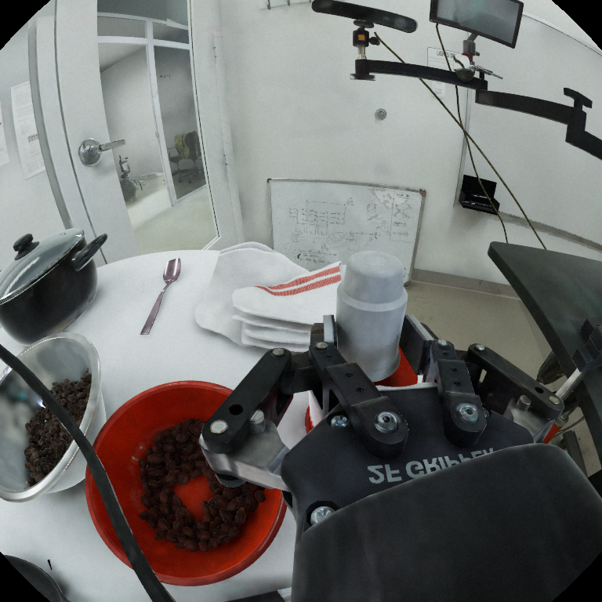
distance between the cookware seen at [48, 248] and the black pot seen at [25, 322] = 13 cm
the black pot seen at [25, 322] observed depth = 27 cm
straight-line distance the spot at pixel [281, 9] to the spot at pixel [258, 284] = 152 cm
